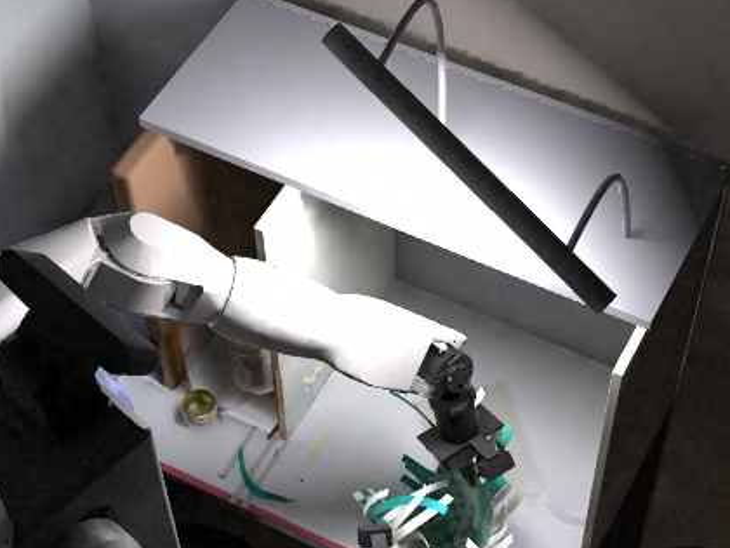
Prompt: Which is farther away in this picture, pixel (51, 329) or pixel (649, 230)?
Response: Pixel (649, 230) is further.

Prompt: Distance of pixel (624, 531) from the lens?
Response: It's 8.7 feet away.

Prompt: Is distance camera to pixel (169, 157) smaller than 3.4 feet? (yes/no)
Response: no

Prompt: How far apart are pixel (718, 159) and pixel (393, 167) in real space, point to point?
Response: 1.4 feet or so.

